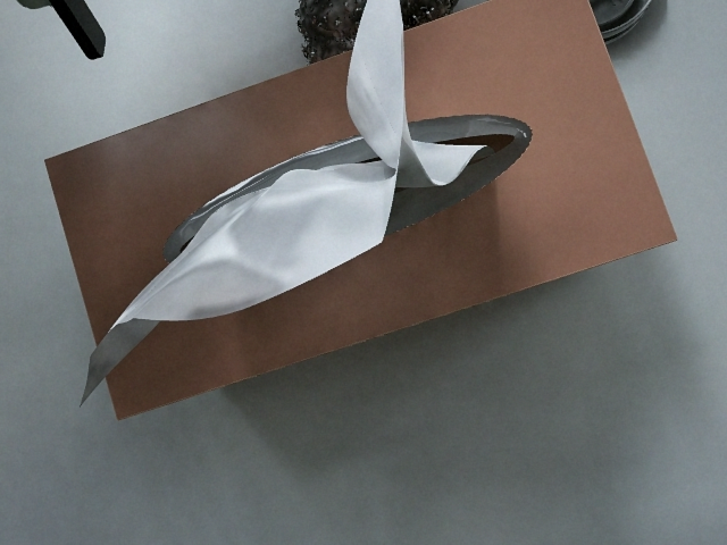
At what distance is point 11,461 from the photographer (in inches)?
15.00

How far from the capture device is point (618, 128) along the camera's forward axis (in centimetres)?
24.1

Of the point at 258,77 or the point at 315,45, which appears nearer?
the point at 315,45

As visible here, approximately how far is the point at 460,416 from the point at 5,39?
0.378 meters

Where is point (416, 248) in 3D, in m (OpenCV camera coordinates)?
(0.021, -0.010, 0.245)

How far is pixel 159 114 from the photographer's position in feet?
1.267

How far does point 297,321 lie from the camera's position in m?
0.247

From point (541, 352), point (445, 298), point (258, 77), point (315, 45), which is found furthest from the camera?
point (258, 77)

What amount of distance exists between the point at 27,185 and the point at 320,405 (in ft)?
0.770

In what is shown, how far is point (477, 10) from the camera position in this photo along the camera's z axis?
24.9 centimetres

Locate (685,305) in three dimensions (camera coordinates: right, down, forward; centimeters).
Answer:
(18.5, 1.9, 35.0)

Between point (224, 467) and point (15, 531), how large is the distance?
139 millimetres

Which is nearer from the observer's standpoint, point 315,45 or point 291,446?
point 315,45

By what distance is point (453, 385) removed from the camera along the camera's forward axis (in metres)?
0.359

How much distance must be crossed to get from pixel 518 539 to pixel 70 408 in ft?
0.922

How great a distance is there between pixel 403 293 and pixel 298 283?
115 millimetres

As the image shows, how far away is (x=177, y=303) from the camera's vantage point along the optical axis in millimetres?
146

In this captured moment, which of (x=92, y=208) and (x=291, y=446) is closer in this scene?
(x=92, y=208)

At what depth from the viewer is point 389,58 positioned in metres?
0.176

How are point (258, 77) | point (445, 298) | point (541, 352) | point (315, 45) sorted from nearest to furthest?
point (445, 298) < point (315, 45) < point (541, 352) < point (258, 77)

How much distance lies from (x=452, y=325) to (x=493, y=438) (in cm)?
7.0

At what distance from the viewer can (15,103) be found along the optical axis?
39.6cm

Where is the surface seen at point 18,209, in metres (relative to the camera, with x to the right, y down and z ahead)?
(-0.221, -0.040, 0.391)
